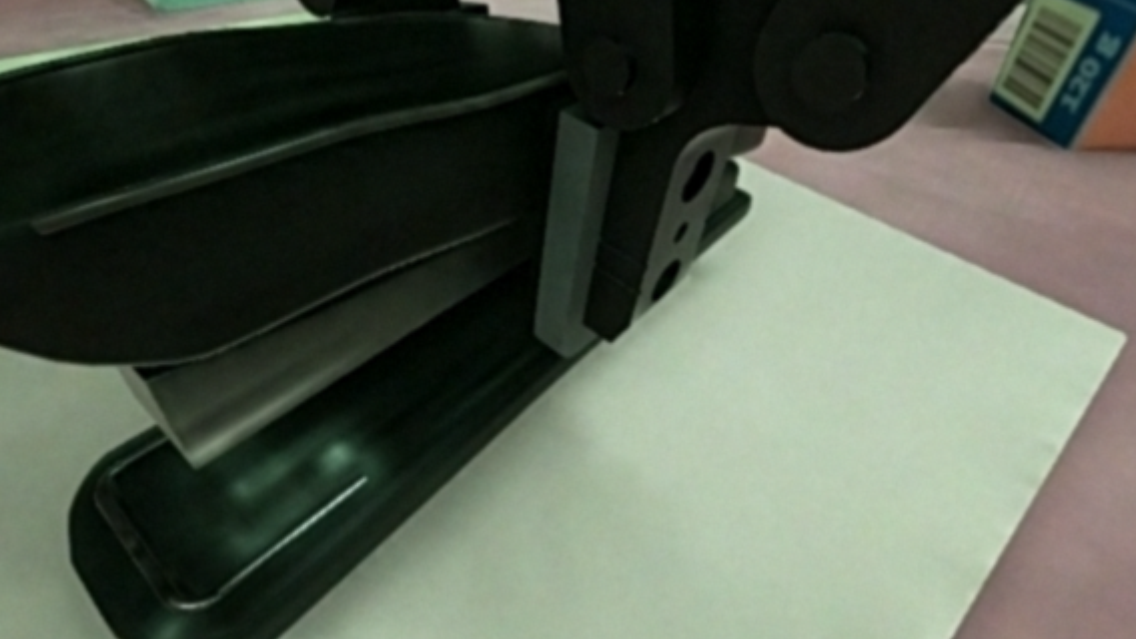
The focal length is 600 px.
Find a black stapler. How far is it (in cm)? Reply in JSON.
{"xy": [369, 307], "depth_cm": 6.6}
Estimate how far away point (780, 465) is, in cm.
10.1
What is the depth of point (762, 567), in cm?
8.8
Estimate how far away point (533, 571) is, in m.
0.086
